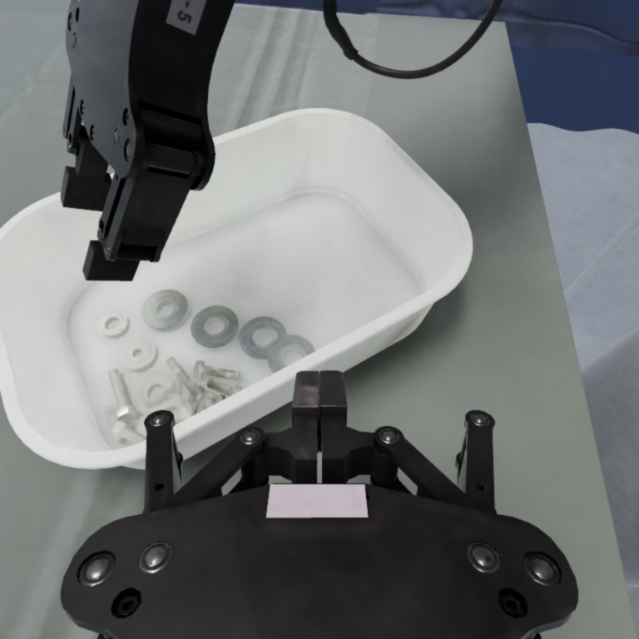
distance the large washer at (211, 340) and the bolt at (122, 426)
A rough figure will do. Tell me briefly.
About 0.07 metres, straight-line.
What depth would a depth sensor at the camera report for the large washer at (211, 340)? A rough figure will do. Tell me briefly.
Depth: 0.26 metres.
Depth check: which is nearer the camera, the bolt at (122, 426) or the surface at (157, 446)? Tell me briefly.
The surface at (157, 446), it seems.
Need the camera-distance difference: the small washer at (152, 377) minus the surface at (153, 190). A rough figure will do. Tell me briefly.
The small washer at (152, 377) sits 0.11 metres further back.
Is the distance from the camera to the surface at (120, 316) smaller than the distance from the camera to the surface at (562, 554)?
no
